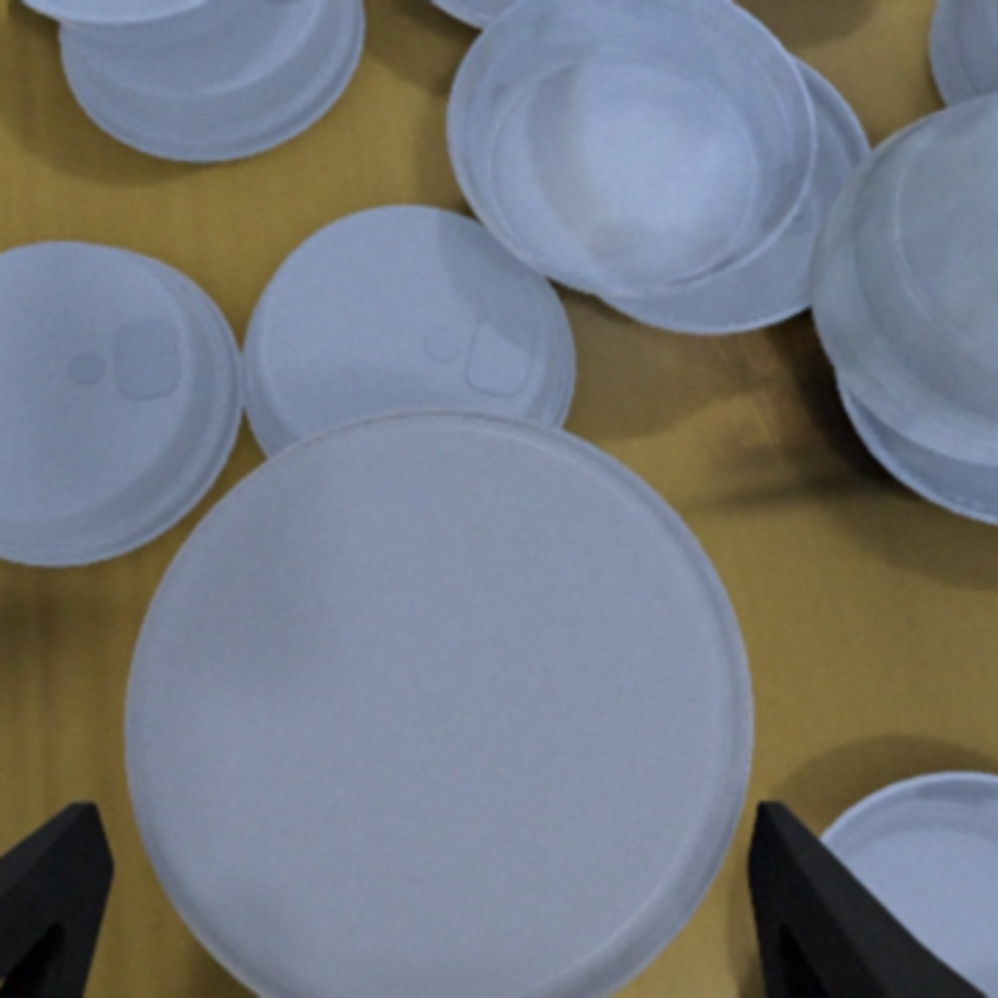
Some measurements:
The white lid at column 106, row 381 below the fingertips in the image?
No.
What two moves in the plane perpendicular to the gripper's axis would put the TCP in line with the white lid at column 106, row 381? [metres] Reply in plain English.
Centering the claw on the white lid at column 106, row 381 means moving it 0.082 m to the left and 0.019 m up.
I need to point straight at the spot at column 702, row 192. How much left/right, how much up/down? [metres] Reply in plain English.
To center the spot at column 702, row 192 on the tool axis, the gripper moves 0.059 m to the right and 0.055 m up.
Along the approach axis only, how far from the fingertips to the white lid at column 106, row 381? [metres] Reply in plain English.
Only counting the approach direction, the white lid at column 106, row 381 is forward of the fingertip plane by 0.116 m.
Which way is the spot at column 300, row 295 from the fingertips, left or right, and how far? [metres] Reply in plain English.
The lateral offset of the spot at column 300, row 295 from the gripper fingertips is 0.038 m to the left.
